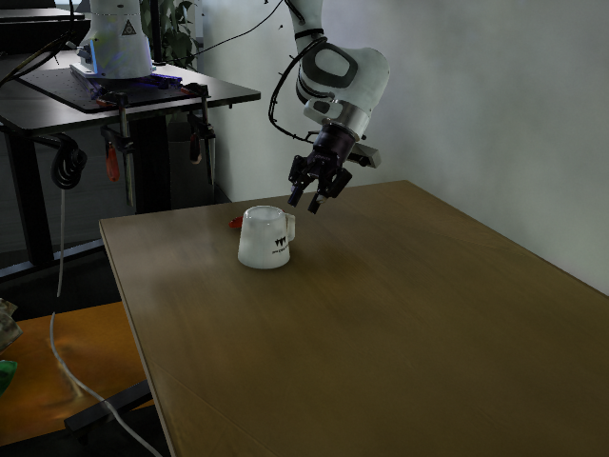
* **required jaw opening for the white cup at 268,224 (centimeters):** 9
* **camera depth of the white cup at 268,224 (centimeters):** 98
